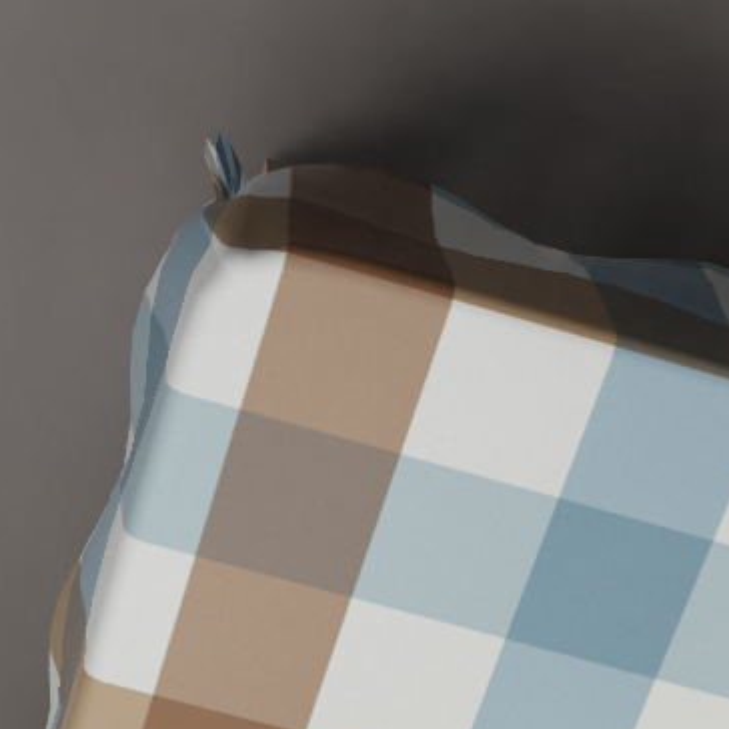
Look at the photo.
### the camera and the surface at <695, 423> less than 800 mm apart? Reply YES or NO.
YES

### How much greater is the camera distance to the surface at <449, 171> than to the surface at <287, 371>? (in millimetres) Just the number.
428

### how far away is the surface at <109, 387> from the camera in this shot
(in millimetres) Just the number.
1036

